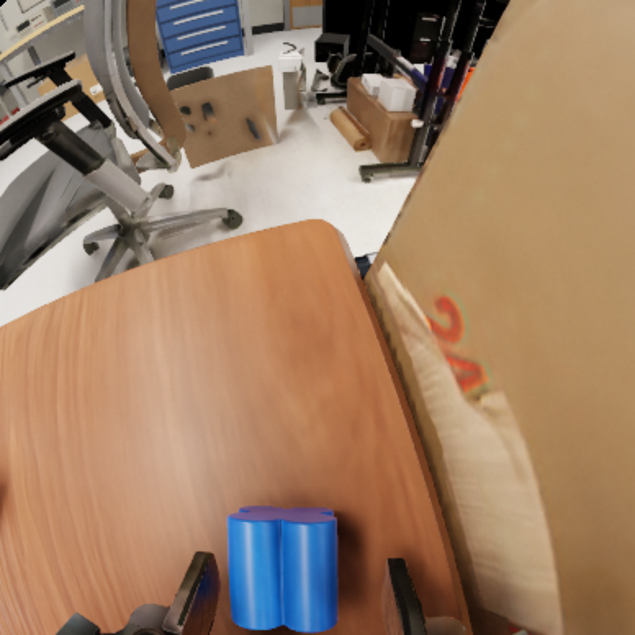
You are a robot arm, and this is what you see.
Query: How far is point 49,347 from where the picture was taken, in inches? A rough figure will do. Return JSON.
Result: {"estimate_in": 6}
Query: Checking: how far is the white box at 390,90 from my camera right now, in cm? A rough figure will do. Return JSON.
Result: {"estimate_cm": 103}
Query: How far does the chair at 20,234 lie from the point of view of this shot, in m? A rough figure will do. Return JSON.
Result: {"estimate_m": 0.52}
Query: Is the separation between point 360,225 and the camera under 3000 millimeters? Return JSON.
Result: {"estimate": true}
